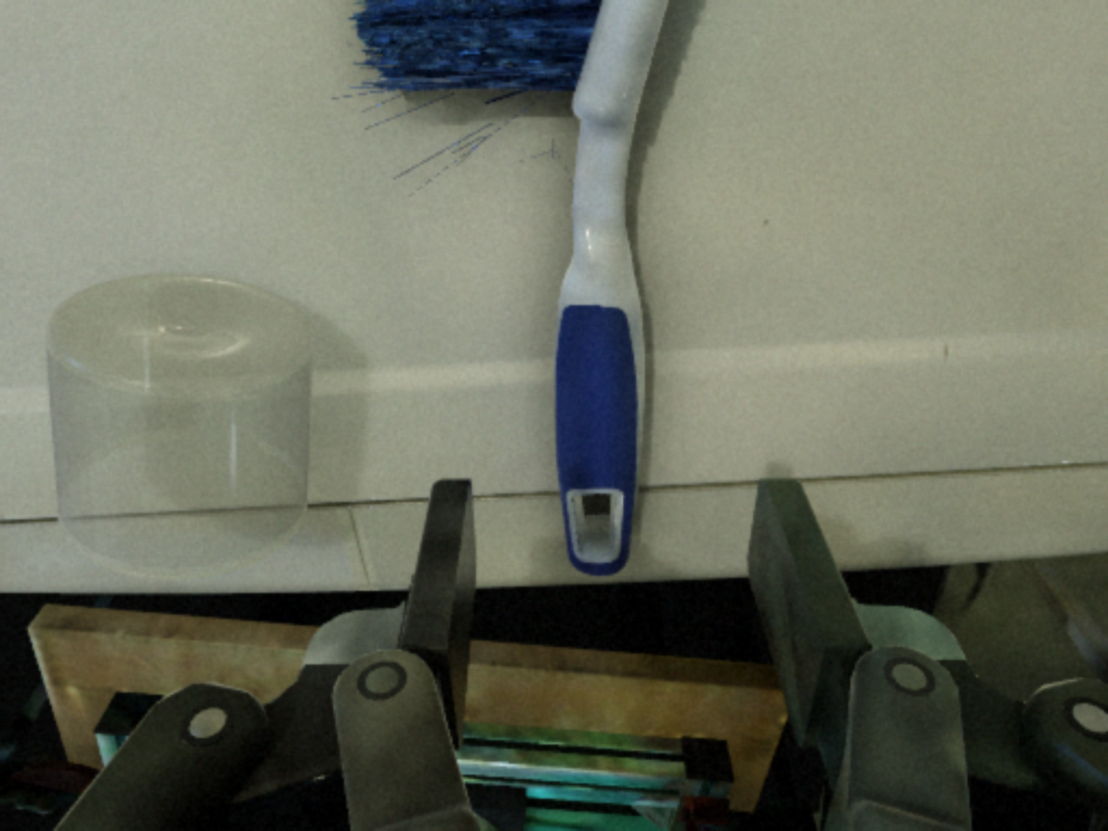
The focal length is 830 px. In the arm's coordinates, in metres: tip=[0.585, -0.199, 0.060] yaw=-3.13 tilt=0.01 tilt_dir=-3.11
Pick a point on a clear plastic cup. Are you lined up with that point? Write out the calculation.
Clear plastic cup: pixel (154, 446)
Spot straight below the gripper: (594, 313)
Error right in the image ≈ -0.102 m
Error up in the image ≈ -0.016 m
Image right, in the arm's axes = (cos(yaw), sin(yaw)) = (cos(-3.13), sin(-3.13)) = (-1.000, -0.012)
Image up, in the arm's axes = (-sin(yaw), cos(yaw)) = (0.012, -1.000)
Move = error right × image right + error up × image up = -0.102 × (-1.000, -0.012) + (-0.016) × (0.012, -1.000) = (0.102, 0.017) m
New position = tip + move = (0.585, -0.199) + (0.102, 0.017) = (0.687, -0.182) m
Distance to move = √(0.102² + 0.017²) = 0.103 m
Lined up (within 0.02 m)? 0.103 ≥ 0.02, so no
